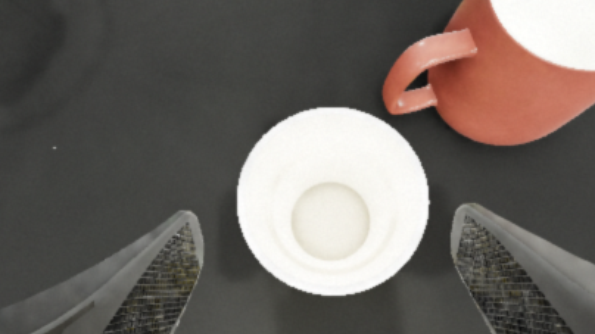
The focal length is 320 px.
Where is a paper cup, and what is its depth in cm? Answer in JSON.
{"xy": [327, 189], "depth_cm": 20.6}
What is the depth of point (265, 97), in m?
0.235
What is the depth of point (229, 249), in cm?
20.9
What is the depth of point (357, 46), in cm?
24.2
